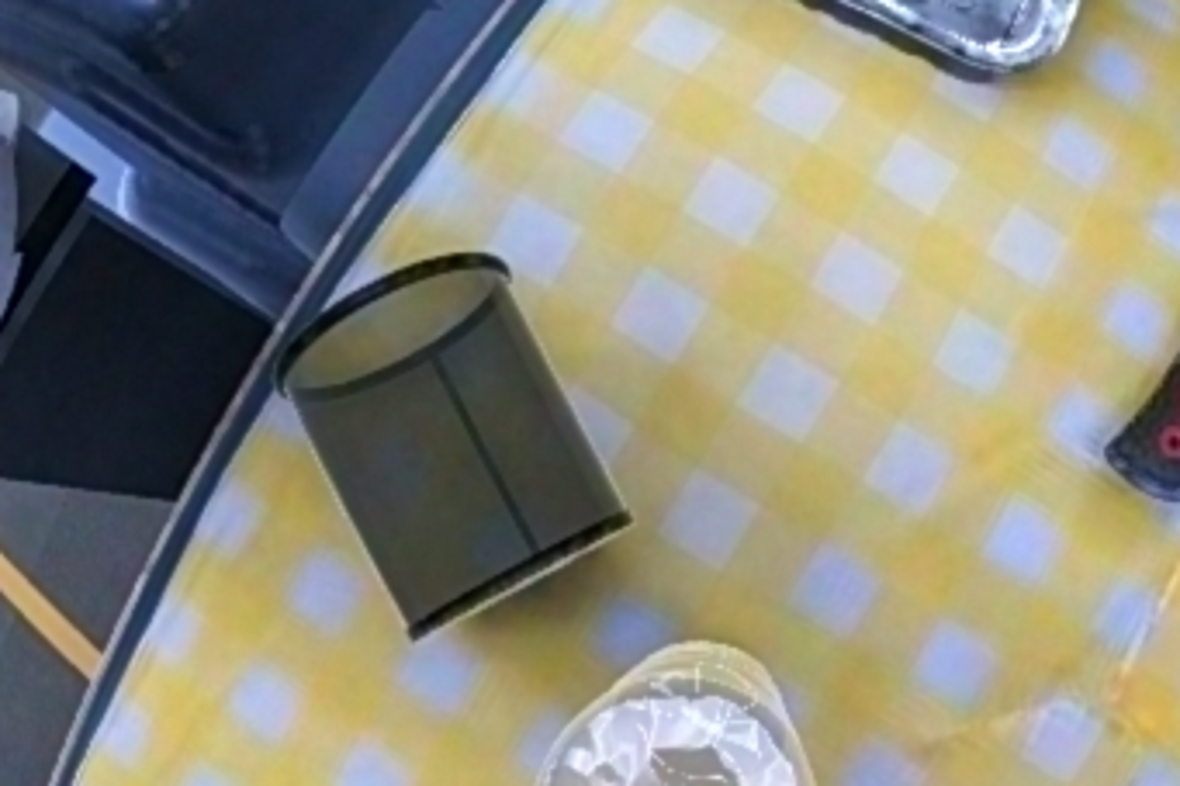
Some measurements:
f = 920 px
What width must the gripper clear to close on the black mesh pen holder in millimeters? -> About 77 millimetres across.
